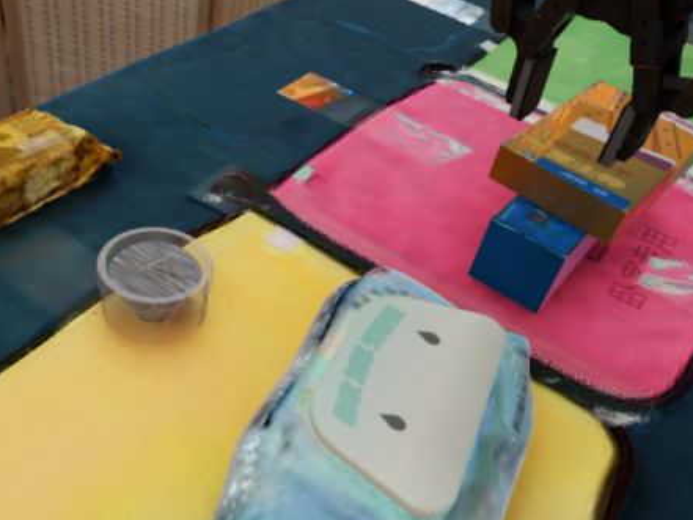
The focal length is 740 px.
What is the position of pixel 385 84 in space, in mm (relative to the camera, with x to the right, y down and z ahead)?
(34, -160, 690)

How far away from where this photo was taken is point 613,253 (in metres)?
0.550

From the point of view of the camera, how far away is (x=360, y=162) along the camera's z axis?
1.898ft

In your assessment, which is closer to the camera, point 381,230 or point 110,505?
point 110,505

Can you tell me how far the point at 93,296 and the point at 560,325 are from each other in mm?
289

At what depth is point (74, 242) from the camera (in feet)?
1.486

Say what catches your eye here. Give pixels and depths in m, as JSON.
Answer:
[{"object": "clear round container", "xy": [170, 329], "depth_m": 0.392}, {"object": "long blue box", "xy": [522, 234], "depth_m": 0.461}, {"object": "yellow biscuit pack", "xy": [33, 159], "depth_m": 0.445}, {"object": "light blue wet wipes pack", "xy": [379, 456], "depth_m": 0.306}]

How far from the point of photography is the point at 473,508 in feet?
1.030

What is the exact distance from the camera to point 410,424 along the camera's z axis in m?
0.322

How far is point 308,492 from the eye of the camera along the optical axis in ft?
0.959

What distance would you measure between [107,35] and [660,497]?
107.0 cm

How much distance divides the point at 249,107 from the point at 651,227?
32.7cm

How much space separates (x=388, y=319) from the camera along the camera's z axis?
1.210 ft

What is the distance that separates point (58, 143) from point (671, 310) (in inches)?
16.36

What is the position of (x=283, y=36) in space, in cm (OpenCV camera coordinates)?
(-6.2, -21.6, 72.7)

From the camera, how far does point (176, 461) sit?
0.348 metres

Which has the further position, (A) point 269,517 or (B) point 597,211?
(B) point 597,211

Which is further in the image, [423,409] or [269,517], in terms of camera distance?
[423,409]
